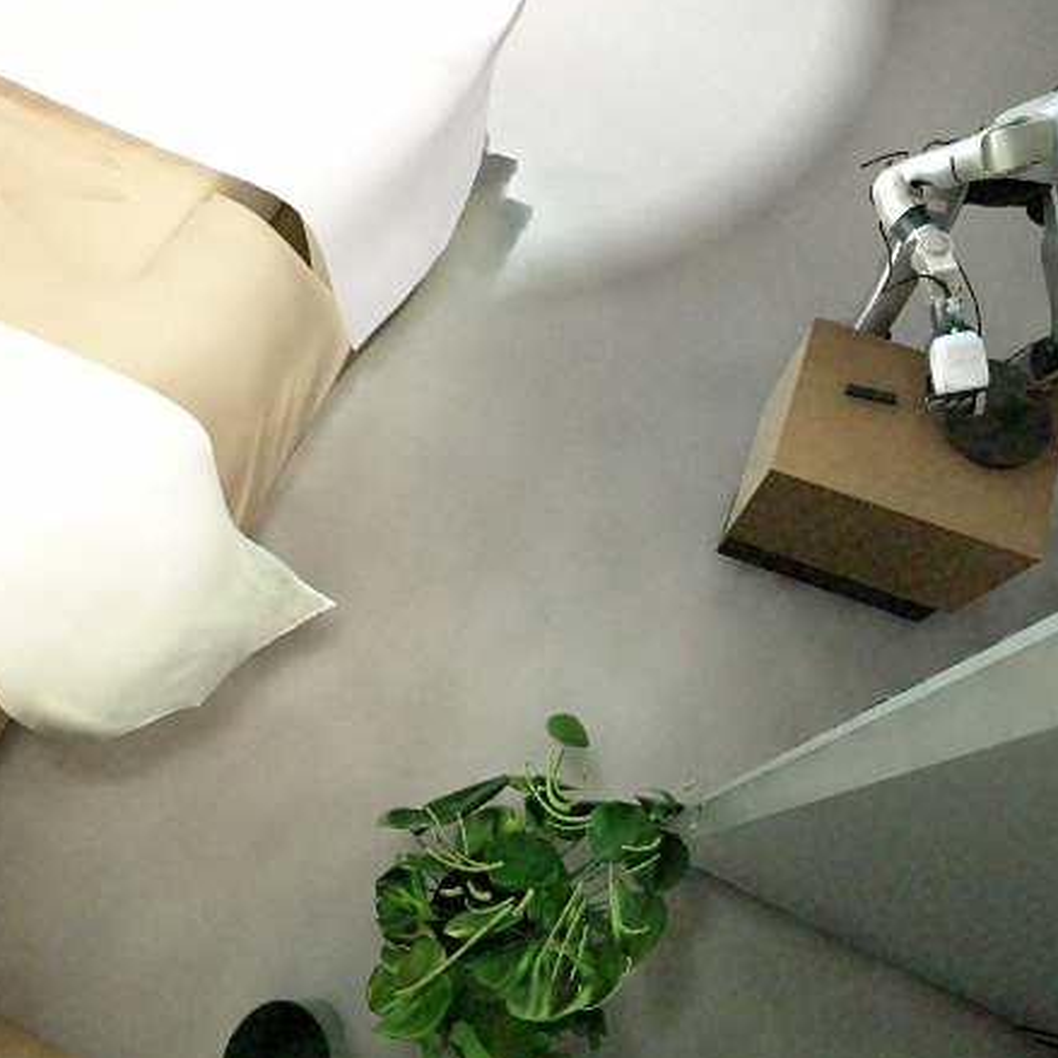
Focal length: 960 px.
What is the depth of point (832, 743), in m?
0.926
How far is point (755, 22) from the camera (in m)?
2.594
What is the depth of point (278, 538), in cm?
204.0
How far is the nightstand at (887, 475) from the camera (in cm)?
165.7
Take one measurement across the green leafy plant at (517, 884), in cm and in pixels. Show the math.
Physical size ≈ 45.6 cm
Opposite edges: (453, 1057), (556, 781)
Size in the image = √((556 - 453)² + (1057 - 781)²) = 295 px
